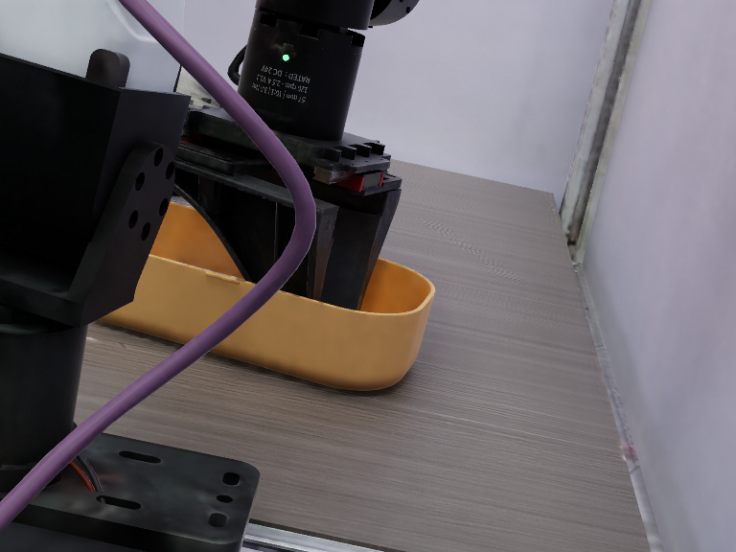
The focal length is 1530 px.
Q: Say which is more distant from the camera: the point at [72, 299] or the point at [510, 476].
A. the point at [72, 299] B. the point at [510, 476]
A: B
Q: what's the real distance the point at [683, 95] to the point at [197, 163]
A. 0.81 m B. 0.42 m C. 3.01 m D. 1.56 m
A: B
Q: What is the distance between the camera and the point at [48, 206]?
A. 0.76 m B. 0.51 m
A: B
